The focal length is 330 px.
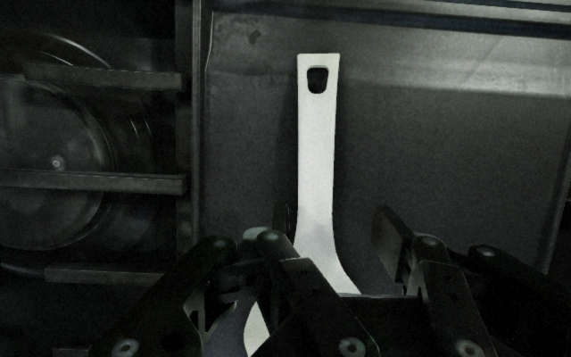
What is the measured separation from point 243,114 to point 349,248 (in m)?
0.107

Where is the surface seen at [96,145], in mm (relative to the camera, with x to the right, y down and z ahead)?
(-126, -22, 217)

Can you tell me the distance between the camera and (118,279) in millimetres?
202

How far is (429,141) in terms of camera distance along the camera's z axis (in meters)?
0.196

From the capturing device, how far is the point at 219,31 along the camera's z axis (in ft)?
0.597

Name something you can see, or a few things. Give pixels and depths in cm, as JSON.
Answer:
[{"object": "white utensil", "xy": [317, 153], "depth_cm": 17.5}]

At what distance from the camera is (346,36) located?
185 millimetres

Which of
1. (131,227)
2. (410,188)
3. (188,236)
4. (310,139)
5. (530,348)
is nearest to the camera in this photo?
(530,348)

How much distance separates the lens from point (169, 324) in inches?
3.06

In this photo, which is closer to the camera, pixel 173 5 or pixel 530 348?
pixel 530 348

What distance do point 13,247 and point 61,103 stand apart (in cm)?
11.5

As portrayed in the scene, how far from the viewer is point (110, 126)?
8.87 inches

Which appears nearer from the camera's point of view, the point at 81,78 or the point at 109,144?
the point at 81,78

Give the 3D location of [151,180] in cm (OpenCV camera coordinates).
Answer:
(-7.8, 0.1, 18.9)

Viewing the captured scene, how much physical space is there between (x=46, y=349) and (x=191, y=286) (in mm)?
269

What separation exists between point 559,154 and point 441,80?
0.294 feet

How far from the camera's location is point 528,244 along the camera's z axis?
212 mm

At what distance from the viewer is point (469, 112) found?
7.60 inches
